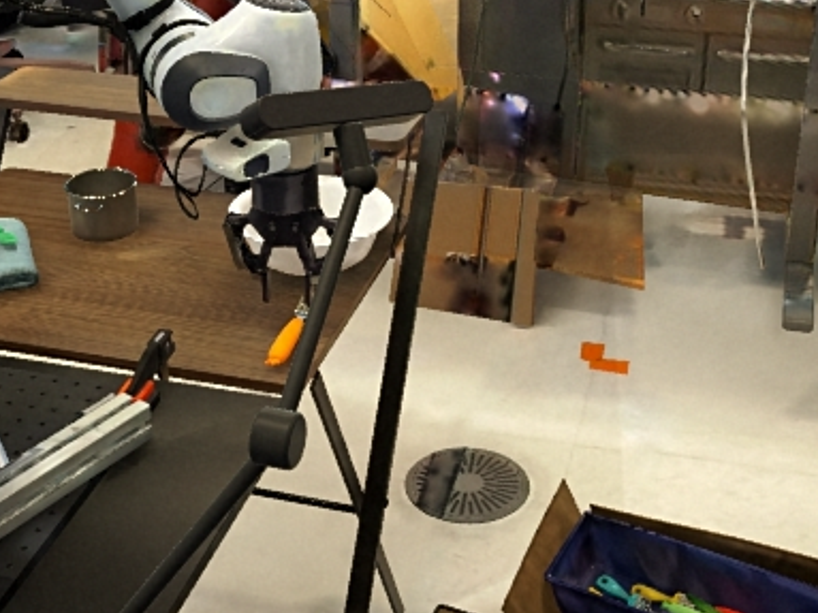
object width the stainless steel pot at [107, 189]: 0.09 m.
